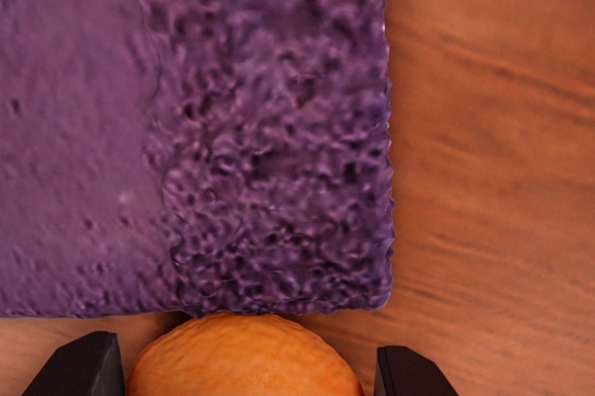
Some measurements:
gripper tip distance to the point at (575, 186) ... 3.3 inches
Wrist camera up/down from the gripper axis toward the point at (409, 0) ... up
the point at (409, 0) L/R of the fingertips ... right
